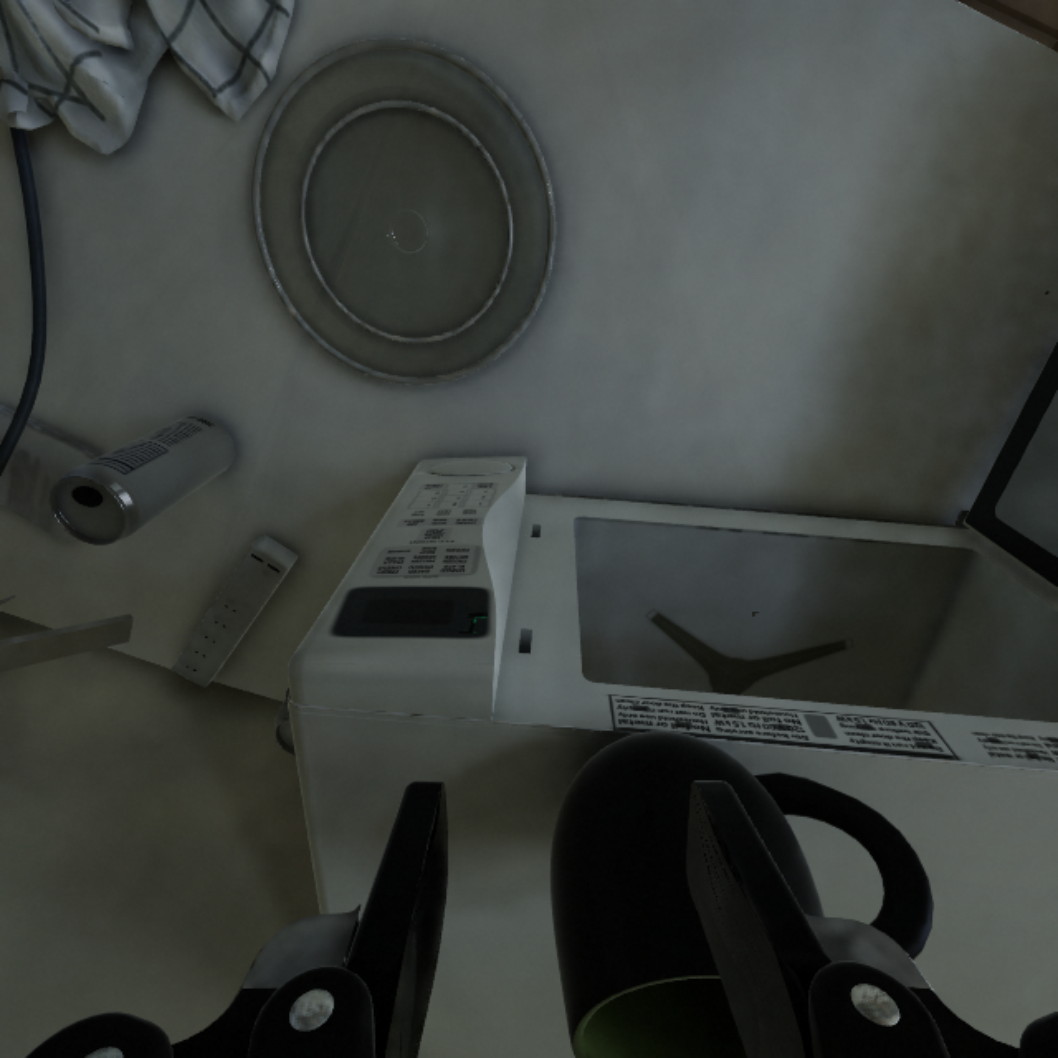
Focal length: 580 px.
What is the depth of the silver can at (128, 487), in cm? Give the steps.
Actual span ≈ 15.3 cm
Edges: (58, 523), (230, 438)
Apparent span = √((230 − 58)² + (523 − 438)²) = 192 px
Depth = focal length × actual span / apparent span = 580 × 15.3 / 192 = 46.2 cm
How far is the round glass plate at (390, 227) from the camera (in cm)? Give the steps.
Actual span ≈ 23.1 cm
Edges: (269, 278), (537, 144)
Apparent span = √((537 − 269)² + (278 − 144)²) = 300 px
Depth = focal length × actual span / apparent span = 580 × 23.1 / 300 = 44.7 cm
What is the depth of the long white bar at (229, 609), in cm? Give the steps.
Actual span ≈ 4.1 cm
Edges: (216, 600), (251, 623)
Apparent span = √((251 − 216)² + (623 − 600)²) = 42 px
Depth = focal length × actual span / apparent span = 580 × 4.1 / 42 = 56.6 cm
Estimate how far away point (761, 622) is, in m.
0.549
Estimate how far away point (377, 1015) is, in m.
0.063
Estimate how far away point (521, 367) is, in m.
0.507
